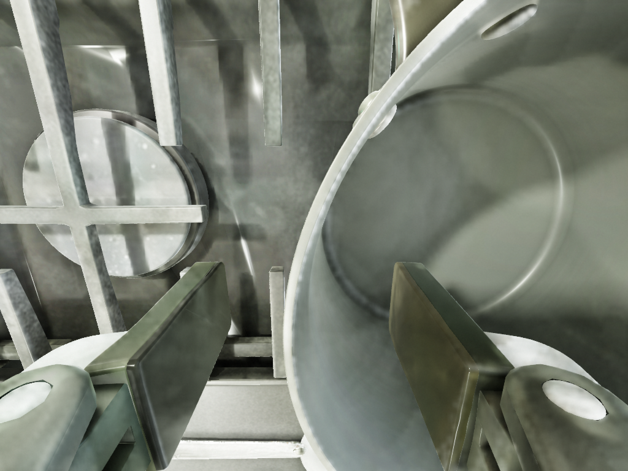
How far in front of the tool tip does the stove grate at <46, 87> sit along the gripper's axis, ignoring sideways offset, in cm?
9.2 centimeters
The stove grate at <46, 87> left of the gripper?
yes
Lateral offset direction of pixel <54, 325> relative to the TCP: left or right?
left
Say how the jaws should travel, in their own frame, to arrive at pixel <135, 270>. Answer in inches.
left 5.2 inches, down 2.0 inches, forward 4.8 inches
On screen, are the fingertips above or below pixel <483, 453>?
above
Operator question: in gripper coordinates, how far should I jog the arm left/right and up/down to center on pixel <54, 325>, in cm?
left 23.0 centimeters, down 11.6 centimeters
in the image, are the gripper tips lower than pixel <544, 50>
yes
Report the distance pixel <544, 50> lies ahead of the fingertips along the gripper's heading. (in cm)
4.7 centimeters
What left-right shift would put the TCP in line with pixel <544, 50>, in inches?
right 3.3 inches
